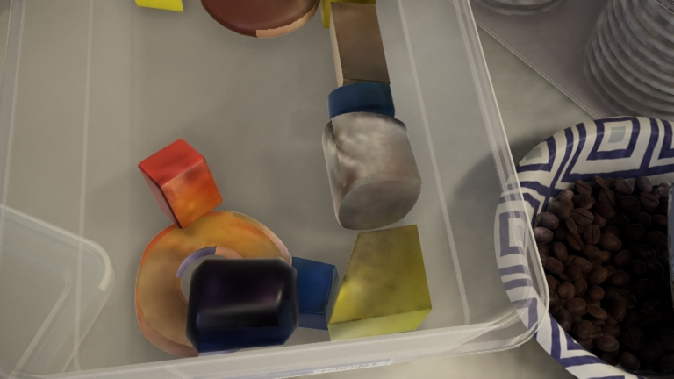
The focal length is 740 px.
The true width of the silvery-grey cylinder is 47 millimeters.
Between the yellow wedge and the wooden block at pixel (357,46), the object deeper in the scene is the wooden block.
